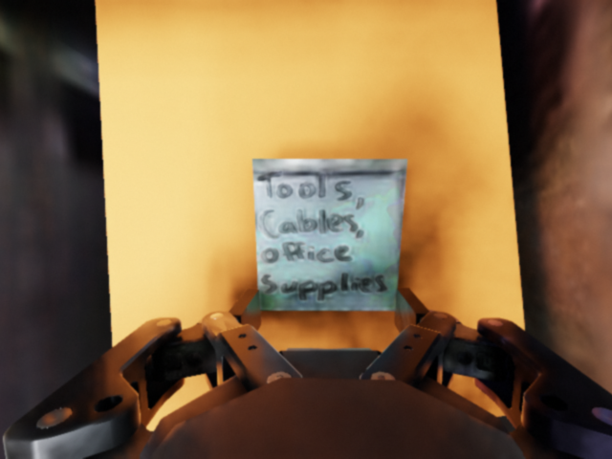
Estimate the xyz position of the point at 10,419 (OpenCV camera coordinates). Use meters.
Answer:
(-0.165, 0.107, 0.178)

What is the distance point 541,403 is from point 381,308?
0.095m

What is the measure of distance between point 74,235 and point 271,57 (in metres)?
0.184

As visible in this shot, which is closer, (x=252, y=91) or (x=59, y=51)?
(x=252, y=91)

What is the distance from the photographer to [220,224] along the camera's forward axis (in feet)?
0.589

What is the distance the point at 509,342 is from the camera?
0.094 metres

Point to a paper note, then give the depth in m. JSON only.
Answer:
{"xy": [356, 248], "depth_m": 0.154}

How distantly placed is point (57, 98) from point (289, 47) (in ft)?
0.545

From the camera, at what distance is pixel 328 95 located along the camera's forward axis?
0.184 metres

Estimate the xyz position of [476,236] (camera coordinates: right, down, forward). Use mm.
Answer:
(112, 5, 184)

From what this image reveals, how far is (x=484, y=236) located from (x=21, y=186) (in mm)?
291

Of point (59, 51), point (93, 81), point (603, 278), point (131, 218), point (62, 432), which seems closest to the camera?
point (62, 432)

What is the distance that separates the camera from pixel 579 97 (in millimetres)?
140

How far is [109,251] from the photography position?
17.7 centimetres

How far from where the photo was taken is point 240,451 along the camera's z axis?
3.2 cm

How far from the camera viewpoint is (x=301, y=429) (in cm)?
3.3

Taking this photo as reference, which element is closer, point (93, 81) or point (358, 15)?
point (358, 15)

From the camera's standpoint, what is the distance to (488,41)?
0.189 m
